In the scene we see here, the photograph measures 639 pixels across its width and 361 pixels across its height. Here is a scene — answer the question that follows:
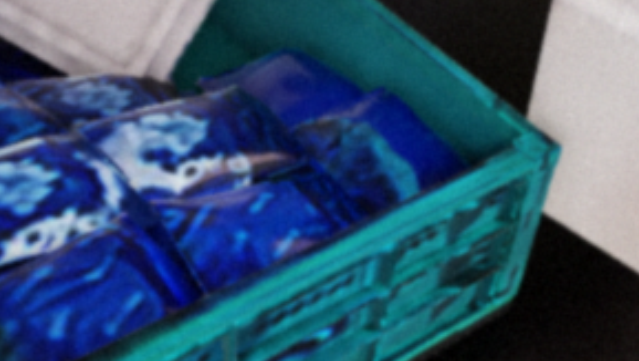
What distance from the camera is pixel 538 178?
69.2cm

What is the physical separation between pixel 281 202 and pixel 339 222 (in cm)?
4.0

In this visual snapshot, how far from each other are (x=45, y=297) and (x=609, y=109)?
0.372 meters

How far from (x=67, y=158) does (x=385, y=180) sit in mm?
218

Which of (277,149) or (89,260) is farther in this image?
(277,149)

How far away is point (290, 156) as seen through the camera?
761 mm

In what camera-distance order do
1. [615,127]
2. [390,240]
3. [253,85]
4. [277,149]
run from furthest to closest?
[253,85] → [277,149] → [615,127] → [390,240]

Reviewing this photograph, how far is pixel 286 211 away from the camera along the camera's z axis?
0.684 metres

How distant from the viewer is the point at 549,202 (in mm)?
755

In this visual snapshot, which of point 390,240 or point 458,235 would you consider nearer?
point 390,240

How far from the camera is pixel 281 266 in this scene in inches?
23.51

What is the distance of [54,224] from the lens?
0.675 metres

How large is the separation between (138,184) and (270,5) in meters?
0.285

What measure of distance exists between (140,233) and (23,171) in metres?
0.090

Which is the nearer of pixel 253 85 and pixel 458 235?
pixel 458 235

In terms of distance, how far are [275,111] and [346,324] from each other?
0.672 feet

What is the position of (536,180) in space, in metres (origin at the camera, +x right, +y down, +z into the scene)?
(0.146, 0.000, 0.692)

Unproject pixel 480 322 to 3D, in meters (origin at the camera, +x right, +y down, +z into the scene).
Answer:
(0.123, 0.108, 0.785)

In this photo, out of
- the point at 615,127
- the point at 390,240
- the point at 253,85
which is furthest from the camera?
the point at 253,85

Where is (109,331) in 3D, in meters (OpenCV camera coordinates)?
(-0.120, 0.086, 0.613)

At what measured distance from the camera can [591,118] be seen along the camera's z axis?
2.254 ft

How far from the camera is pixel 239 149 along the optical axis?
74.7cm

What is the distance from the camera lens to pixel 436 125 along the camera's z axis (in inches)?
30.78
